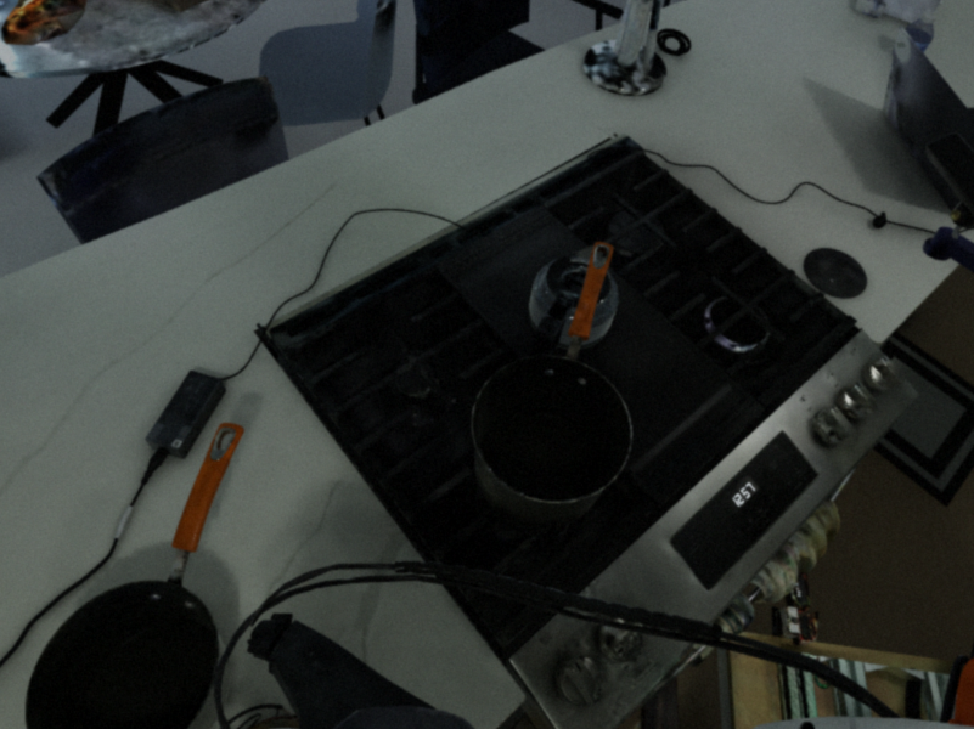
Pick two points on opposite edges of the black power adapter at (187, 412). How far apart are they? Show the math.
Actual span: about 10.9 cm
Edge pixels: (165, 448), (210, 375)
Apparent span = sqrt((210 - 165)^2 + (448 - 375)^2) = 86 px
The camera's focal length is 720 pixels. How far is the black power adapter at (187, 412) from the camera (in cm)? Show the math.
Distance from the camera = focal length * actual span / apparent span = 720 * 10.9 / 86 = 91.3 cm
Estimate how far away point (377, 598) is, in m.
0.85
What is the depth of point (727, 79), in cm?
159.0
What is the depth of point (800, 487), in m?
1.01
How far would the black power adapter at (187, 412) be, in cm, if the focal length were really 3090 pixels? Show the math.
Distance from the camera = focal length * actual span / apparent span = 3090 * 10.9 / 86 = 391.6 cm
